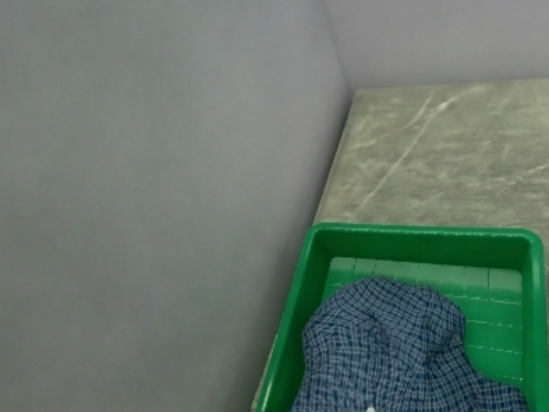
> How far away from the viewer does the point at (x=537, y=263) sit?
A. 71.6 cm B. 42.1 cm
B
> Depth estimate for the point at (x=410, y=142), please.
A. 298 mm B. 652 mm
B
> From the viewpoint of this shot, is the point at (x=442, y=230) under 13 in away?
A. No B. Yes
A
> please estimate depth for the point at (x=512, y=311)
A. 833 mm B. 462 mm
B
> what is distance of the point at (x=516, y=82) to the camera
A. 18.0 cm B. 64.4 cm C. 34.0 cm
B
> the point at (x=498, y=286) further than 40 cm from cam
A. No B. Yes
B
